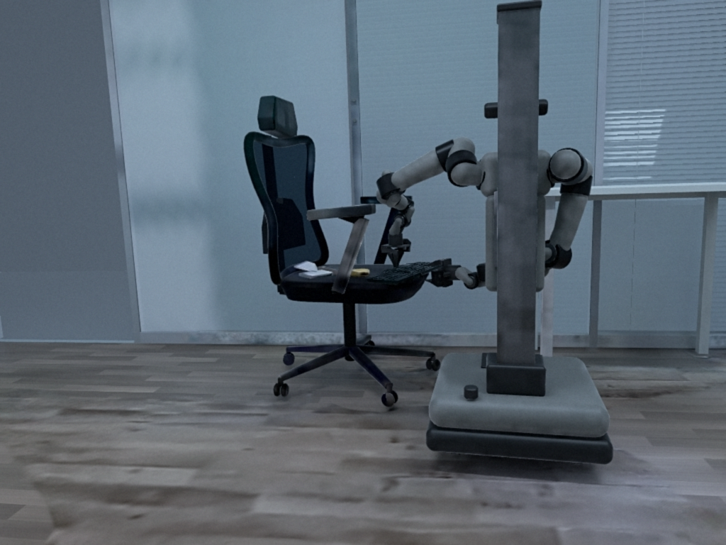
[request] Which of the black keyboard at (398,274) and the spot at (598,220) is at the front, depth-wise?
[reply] black keyboard at (398,274)
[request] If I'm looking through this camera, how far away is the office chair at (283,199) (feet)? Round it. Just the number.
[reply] 7
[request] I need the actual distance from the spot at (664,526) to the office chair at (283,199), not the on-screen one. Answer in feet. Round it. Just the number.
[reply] 5
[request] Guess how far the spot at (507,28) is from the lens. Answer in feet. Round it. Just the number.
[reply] 5
